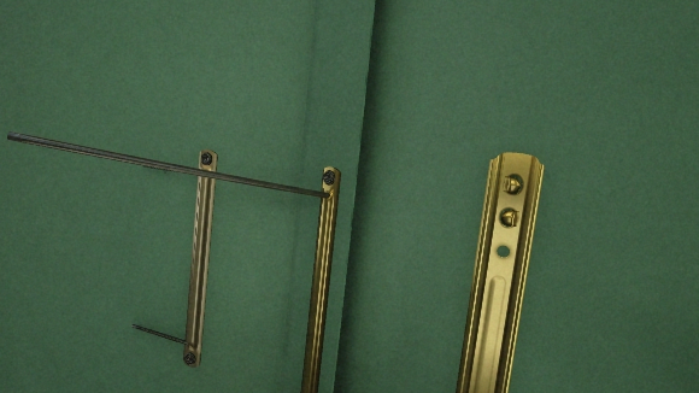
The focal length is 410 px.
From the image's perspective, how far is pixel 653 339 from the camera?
12.5 cm

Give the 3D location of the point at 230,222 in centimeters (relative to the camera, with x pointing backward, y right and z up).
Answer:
(-17.9, -5.2, -1.1)

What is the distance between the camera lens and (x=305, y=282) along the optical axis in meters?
0.162

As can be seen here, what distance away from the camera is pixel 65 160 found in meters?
0.212

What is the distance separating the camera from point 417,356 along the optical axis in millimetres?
153

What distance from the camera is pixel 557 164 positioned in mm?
132

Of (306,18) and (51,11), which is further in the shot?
(51,11)

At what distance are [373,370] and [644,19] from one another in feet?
0.495

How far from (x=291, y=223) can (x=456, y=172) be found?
0.228 ft

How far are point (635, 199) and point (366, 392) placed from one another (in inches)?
4.64

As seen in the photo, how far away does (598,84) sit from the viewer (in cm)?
12.6

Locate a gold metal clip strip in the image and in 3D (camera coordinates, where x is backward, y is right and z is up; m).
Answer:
(491, 344), at (-0.142, 0.050, -0.052)

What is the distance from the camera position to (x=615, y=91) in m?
0.125

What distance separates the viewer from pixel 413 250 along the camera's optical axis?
0.151 m

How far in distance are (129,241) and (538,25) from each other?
198mm

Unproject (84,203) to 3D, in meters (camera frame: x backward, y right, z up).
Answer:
(-0.209, -0.133, -0.003)

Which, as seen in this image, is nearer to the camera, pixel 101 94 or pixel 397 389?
pixel 397 389

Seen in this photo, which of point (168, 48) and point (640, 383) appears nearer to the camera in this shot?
point (640, 383)
